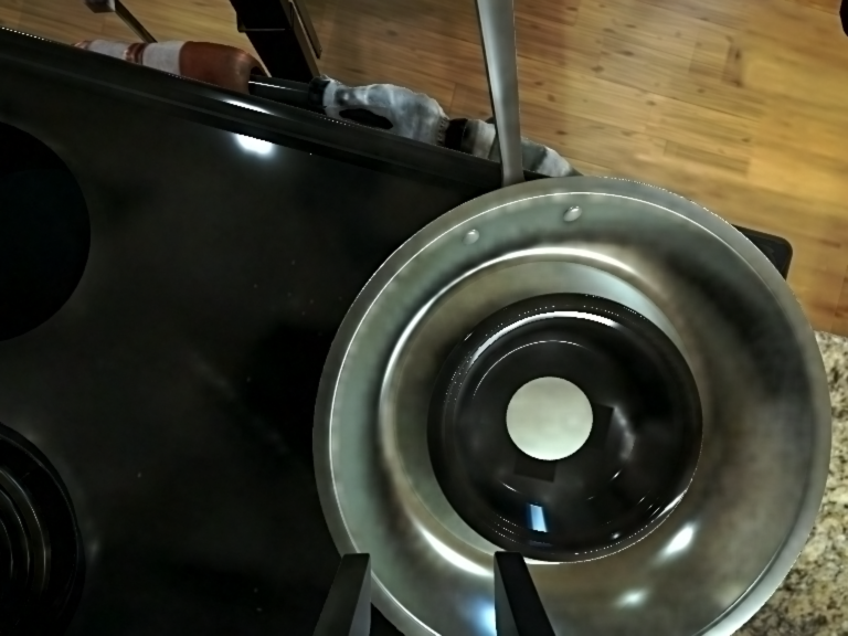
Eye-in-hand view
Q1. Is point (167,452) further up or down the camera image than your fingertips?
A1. up

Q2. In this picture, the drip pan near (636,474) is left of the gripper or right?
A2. right

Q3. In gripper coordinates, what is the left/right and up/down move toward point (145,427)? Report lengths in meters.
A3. left 0.214m; down 0.013m

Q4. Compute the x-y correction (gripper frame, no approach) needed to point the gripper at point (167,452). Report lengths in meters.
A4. left 0.198m; down 0.032m

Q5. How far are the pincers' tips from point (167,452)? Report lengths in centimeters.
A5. 25.7cm

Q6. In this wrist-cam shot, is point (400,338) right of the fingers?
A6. no

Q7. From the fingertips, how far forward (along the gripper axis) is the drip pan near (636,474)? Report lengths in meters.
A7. 0.143m

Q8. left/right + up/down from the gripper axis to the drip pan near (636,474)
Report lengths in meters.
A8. right 0.149m; down 0.040m

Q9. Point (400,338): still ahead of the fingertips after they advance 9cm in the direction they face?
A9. yes

